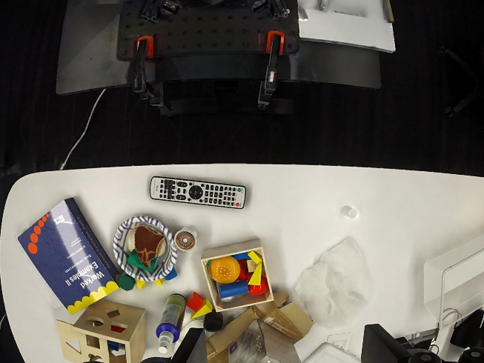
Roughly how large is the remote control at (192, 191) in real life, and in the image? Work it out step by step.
Actual span ≈ 20.6 cm
Edges: (149, 187), (245, 197)
Span in pixels = √((245 - 149)² + (197 - 187)²) = 97 px
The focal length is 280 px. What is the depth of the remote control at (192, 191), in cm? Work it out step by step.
Distance = focal length · actual span / span in pixels = 280 · 20.6 / 97 = 59.5 cm
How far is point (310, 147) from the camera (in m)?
1.360
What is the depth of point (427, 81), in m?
1.361
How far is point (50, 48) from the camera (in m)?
1.095
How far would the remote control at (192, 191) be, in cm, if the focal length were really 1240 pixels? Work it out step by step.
Distance = focal length · actual span / span in pixels = 1240 · 20.6 / 97 = 263.3 cm
